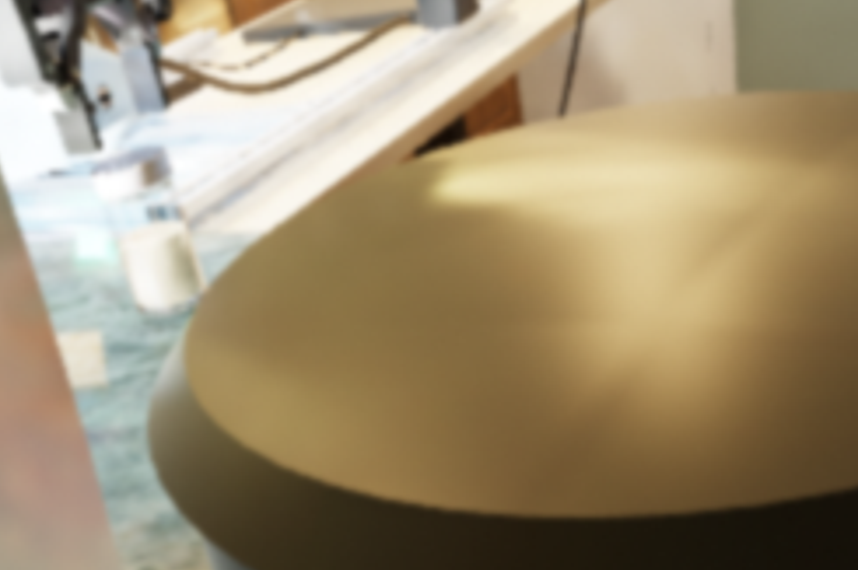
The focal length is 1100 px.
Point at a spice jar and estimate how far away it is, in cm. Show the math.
Location: (180, 274)
Edges: (137, 192), (178, 314)
Size in the image = √((178 - 137)² + (314 - 192)²) = 129 px
Actual size ≈ 7.5 cm
Distance from the camera = focal length · actual size / size in the image = 1100 · 7.5 / 129 = 64.0 cm
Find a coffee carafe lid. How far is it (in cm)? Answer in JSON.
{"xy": [548, 477], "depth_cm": 9.4}
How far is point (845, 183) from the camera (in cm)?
13.1
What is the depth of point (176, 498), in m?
0.12
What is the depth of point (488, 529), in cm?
9.2
